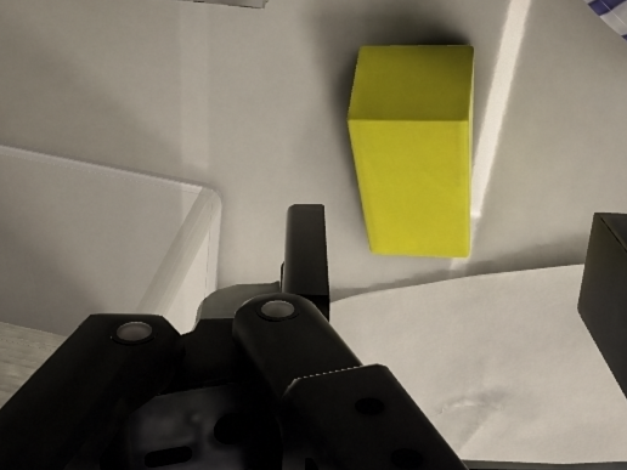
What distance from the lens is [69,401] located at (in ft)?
0.34

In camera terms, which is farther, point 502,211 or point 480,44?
point 502,211

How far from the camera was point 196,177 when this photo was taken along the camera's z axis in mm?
275

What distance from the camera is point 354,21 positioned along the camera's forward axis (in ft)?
0.78

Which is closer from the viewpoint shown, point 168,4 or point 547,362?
point 168,4

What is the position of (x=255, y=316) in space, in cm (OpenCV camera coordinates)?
(-0.8, 1.1, 12.2)

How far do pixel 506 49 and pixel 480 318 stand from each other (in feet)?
0.28

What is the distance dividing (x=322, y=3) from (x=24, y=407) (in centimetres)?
16.0

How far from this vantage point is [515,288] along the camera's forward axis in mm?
271

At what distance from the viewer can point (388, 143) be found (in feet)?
0.76

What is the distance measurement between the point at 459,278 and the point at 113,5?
4.88 inches

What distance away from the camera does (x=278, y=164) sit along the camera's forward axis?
0.27m

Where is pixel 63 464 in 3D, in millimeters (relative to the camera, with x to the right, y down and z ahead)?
(-25, 23, 95)

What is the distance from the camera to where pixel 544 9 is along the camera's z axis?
22.8 cm

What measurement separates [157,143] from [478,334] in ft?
0.37

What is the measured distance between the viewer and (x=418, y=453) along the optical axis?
89 millimetres

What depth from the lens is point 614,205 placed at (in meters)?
0.25

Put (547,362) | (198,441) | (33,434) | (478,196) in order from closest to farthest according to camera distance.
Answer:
(33,434)
(198,441)
(478,196)
(547,362)

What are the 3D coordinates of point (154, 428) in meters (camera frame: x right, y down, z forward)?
(-0.020, 0.024, 0.117)

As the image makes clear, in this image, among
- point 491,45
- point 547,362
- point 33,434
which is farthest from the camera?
point 547,362

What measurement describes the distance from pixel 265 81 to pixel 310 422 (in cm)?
16.9

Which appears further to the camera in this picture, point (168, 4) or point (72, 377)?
point (168, 4)
